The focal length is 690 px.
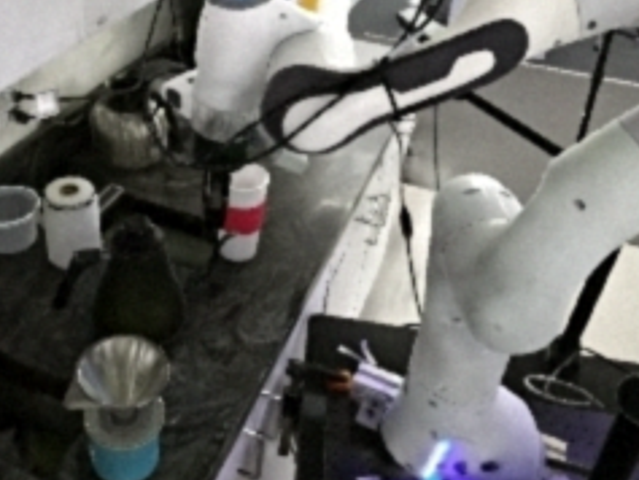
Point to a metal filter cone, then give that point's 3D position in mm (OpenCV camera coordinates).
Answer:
[136,384], at (-230, 174, 847)

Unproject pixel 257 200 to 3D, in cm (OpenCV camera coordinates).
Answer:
(-11.2, -6.9, 116.0)

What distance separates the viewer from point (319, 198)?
1.423m

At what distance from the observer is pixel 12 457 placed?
3.609ft

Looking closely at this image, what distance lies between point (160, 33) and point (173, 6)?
3.81 inches

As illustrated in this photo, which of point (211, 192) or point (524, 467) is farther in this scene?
point (524, 467)

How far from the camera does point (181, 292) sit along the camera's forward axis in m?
1.079

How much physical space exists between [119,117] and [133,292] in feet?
1.624

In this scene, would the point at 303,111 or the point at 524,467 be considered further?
the point at 524,467

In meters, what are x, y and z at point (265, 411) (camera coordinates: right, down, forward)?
(-0.106, 0.288, 1.242)

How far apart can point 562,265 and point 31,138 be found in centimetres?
98.7

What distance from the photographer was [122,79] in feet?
4.548

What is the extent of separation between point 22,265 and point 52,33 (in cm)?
52.6

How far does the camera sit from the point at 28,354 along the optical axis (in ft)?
3.288

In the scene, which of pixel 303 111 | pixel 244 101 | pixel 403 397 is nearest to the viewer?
pixel 303 111

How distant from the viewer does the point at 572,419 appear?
1224 mm

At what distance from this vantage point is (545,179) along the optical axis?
31.72 inches

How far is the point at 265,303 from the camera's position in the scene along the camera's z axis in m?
1.165
